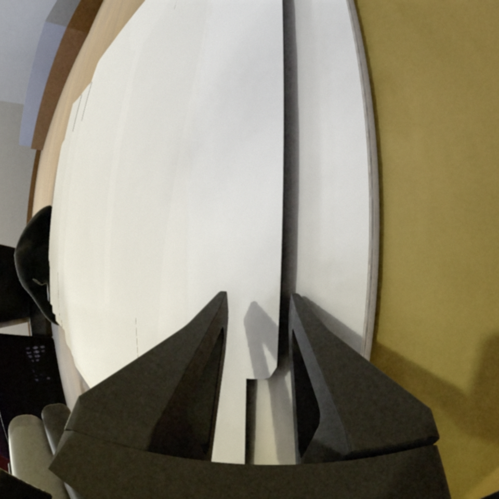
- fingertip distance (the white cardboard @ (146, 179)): 0.158 metres
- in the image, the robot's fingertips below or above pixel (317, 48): below
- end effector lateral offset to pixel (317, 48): right by 0.027 metres
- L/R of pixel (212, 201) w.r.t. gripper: left
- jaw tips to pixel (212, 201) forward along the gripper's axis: 0.053 metres
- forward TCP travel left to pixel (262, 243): 0.016 metres
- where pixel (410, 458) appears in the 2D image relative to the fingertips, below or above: below
